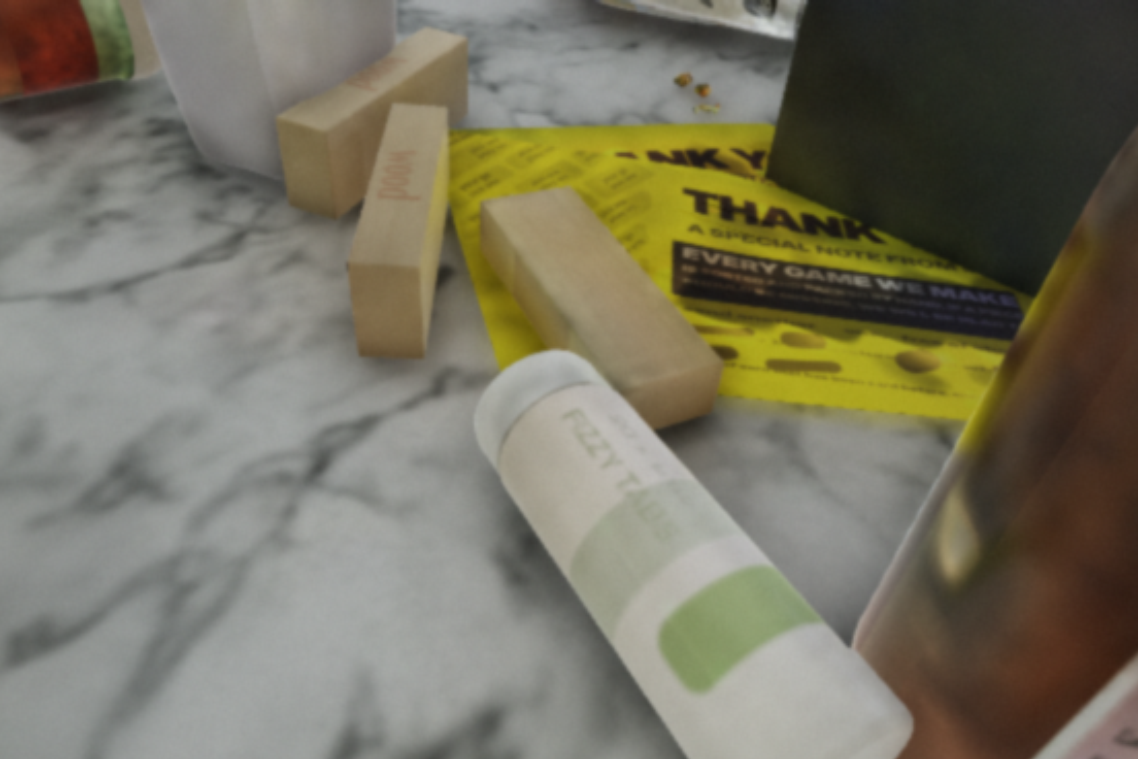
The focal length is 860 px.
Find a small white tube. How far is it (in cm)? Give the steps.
Location: (712, 609)
Edge pixels: (625, 665), (758, 547)
Span in the image = √((758 - 625)² + (665 - 547)²) = 178 px
True span ≈ 2.6 cm
Depth = focal length × true span / span in the image = 860 × 2.6 / 178 = 12.6 cm
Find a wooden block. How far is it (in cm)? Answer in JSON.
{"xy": [590, 320], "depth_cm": 18.4}
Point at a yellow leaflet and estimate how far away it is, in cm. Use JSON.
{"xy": [704, 149], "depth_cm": 27.4}
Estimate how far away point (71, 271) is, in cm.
20.5
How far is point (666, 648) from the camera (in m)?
0.119
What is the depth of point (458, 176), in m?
0.246
